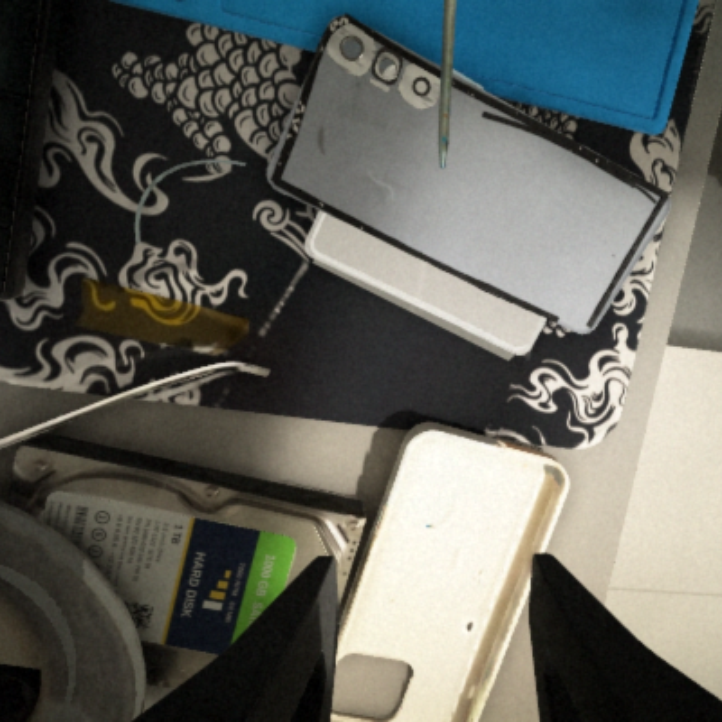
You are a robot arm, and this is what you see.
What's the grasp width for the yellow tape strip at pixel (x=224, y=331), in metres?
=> 0.02
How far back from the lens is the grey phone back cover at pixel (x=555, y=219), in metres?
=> 0.29
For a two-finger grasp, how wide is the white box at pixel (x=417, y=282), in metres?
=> 0.02
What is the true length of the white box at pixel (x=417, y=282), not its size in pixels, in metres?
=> 0.11
